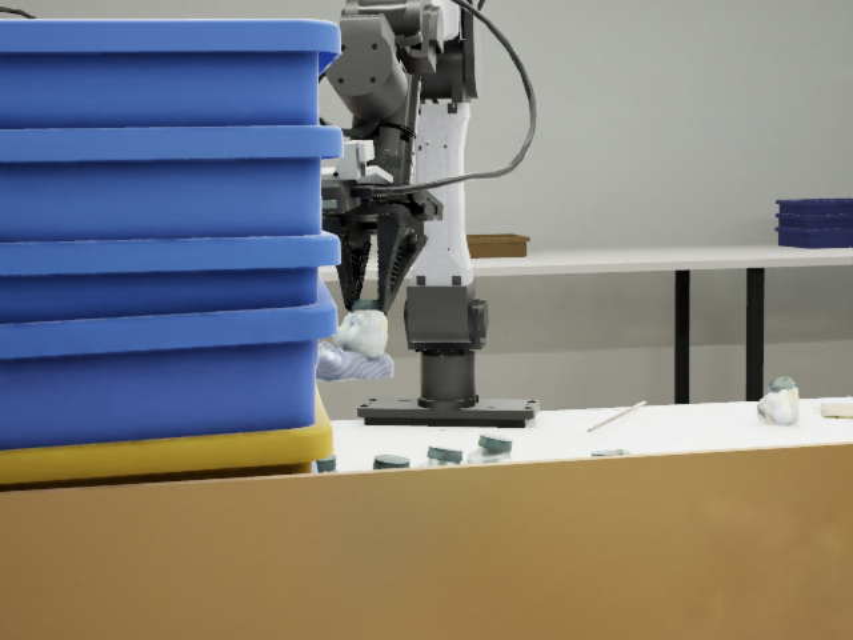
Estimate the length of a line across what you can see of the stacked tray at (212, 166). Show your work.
Physical size: about 5.1 cm
Edges: (171, 126), (172, 238)
Size in the image = sqrt((172 - 171)^2 + (238 - 126)^2) = 112 px
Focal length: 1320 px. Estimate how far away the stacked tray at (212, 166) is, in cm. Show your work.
Distance from the camera = focal length * physical size / size in the image = 1320 * 5.1 / 112 = 60.1 cm
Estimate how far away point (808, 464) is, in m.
0.63
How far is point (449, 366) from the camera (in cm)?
144.8
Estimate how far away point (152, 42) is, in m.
0.58
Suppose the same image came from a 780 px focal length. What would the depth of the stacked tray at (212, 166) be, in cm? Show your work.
Distance from the camera = focal length * physical size / size in the image = 780 * 5.1 / 112 = 35.5 cm
